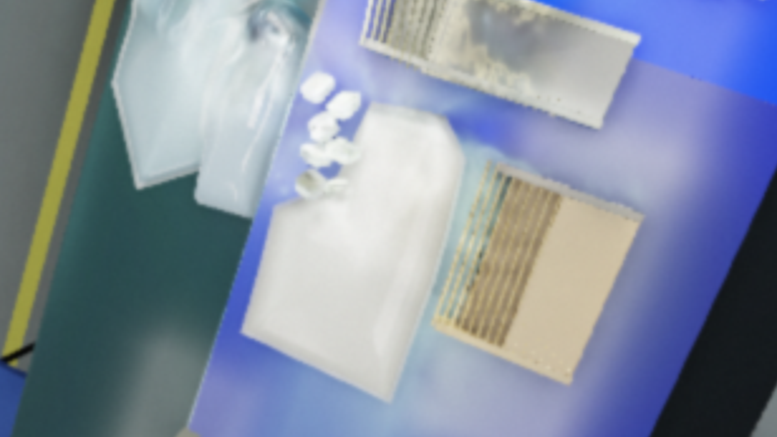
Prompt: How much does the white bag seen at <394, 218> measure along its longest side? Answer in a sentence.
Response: In the real world, the longest dimension of the white bag seen at <394, 218> is about 436 millimetres.

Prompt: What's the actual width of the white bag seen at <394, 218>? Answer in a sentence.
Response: For the white bag seen at <394, 218>, the width is 277 millimetres.

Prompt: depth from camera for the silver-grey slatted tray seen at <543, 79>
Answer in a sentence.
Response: Seen from the camera, the silver-grey slatted tray seen at <543, 79> lies at a depth of 746 millimetres.

